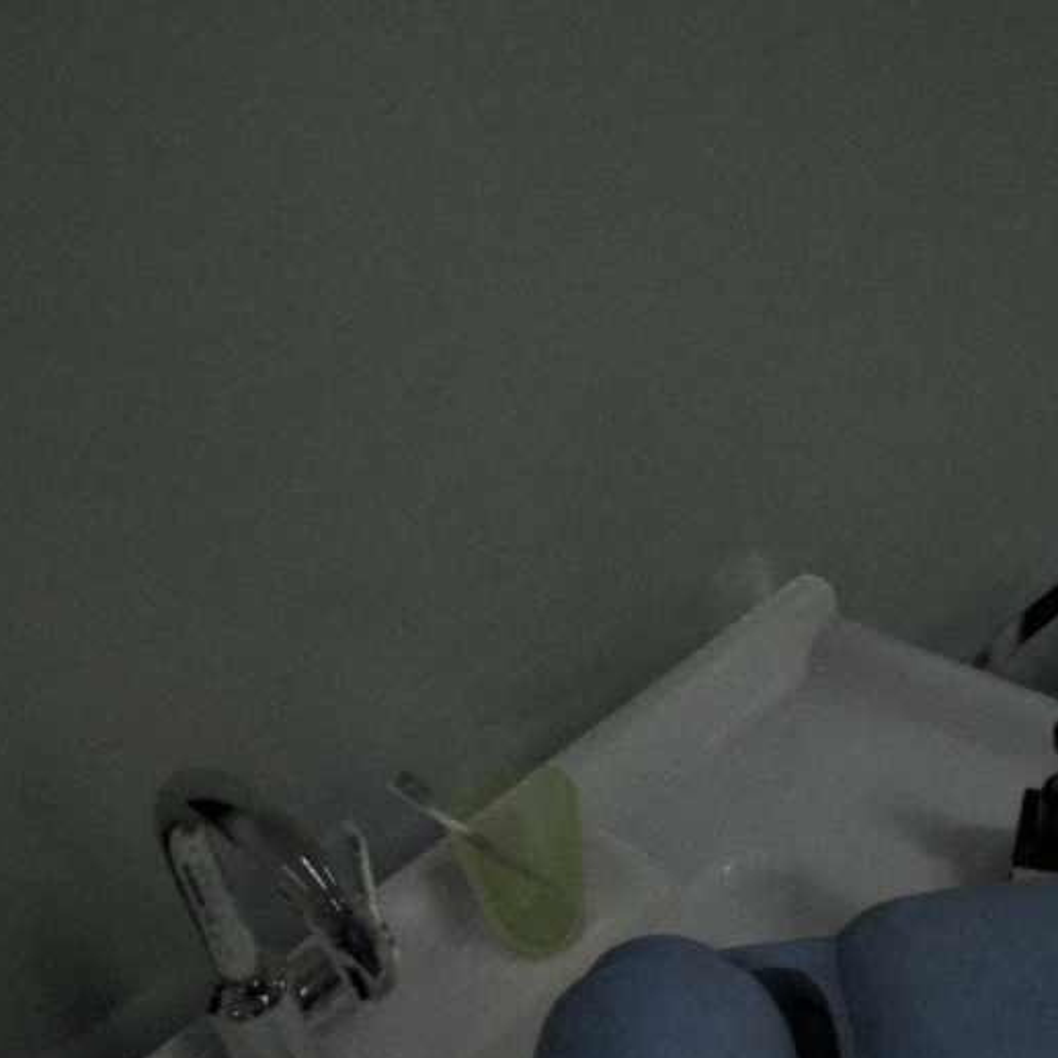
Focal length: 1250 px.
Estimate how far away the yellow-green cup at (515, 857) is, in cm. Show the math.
Real size ≈ 11.5 cm
Edge pixels: (507, 762), (525, 959)
Apparent size = sqrt((525 - 507)^2 + (959 - 762)^2) = 198 px
Depth = focal length * real size / apparent size = 1250 * 11.5 / 198 = 72.6 cm
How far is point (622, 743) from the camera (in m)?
0.83
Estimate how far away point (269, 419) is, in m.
0.75
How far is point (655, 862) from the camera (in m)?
0.80
